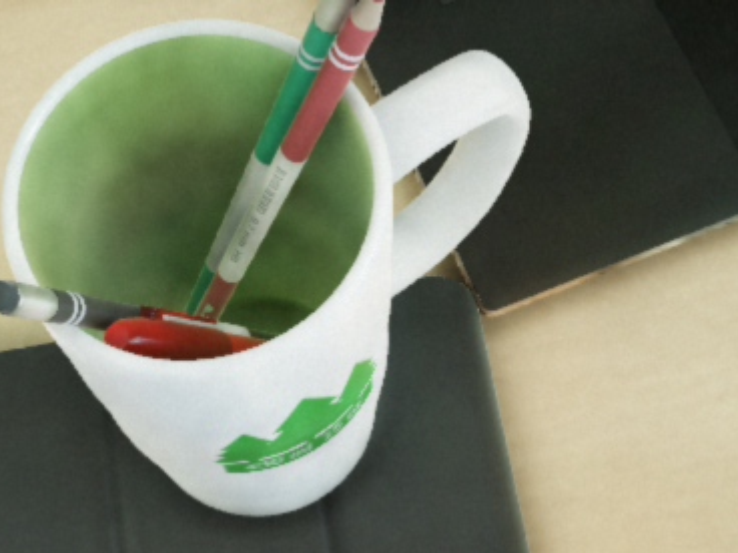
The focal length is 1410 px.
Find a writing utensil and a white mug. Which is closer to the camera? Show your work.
Writing utensil: at (109, 311), depth ~ 30.1 cm
White mug: at (289, 427), depth ~ 33.9 cm
Compare the depths: 30.1 < 33.9
Closer: writing utensil
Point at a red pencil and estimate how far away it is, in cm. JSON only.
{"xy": [243, 253], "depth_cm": 36.4}
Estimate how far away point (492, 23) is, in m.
0.47
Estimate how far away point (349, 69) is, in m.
0.29
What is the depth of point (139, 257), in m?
0.40
